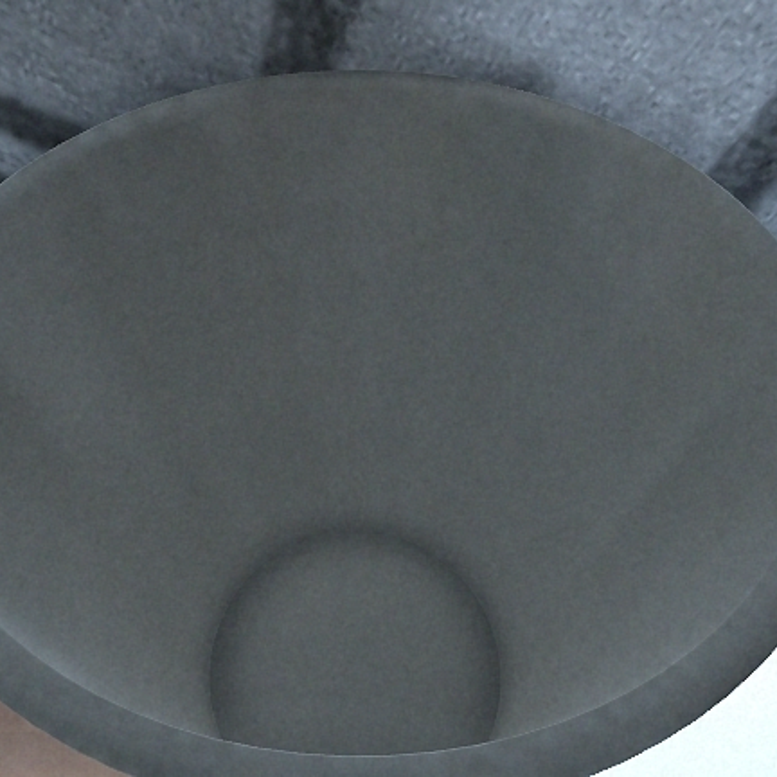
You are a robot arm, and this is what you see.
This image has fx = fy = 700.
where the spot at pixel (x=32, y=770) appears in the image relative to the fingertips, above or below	below
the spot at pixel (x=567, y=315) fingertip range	3.1 centimeters
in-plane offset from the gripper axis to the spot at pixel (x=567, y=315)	right: 2.4 centimeters, up: 1.2 centimeters
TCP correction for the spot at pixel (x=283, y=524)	left: 1.8 centimeters, down: 3.9 centimeters
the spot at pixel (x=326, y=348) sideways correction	left: 0.8 centimeters
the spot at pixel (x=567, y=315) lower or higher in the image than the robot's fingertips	higher
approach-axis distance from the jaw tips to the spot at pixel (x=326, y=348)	3.3 centimeters
